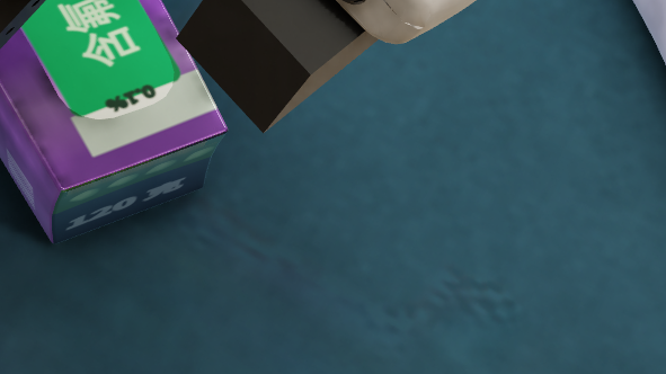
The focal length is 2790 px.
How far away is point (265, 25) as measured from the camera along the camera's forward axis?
0.516 metres

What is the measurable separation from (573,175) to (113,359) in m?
0.155

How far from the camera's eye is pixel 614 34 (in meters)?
0.863

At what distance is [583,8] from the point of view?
0.865 m

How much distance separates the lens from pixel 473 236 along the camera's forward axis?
2.675ft

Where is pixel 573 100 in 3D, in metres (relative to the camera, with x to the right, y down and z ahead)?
(0.073, -0.026, 0.847)

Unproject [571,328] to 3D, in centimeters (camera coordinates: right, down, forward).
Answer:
(6.9, 4.1, 80.8)

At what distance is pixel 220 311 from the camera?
0.785 metres

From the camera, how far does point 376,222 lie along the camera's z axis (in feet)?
2.659

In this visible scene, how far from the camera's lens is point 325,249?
2.631ft

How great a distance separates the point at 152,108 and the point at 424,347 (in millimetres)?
106

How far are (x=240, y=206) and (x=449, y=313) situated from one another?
0.221ft

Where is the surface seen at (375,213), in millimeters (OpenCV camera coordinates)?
(12, 8, 812)

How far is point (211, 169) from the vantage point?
0.807m

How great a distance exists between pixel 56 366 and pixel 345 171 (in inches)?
4.29

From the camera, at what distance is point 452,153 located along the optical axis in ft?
2.716
